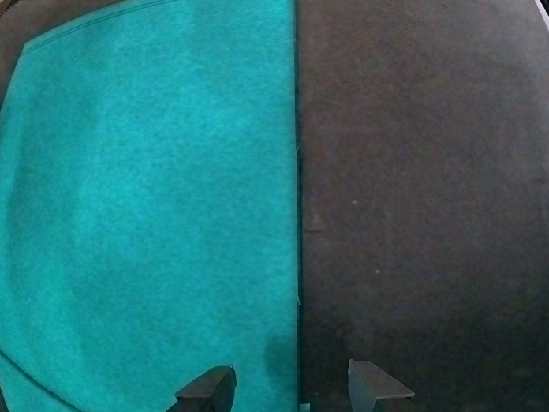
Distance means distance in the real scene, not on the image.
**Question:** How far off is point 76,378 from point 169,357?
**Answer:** 86 mm

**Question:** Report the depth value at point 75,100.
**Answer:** 161 mm

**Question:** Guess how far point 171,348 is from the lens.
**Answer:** 137 mm

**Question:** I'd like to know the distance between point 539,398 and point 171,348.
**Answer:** 277 mm

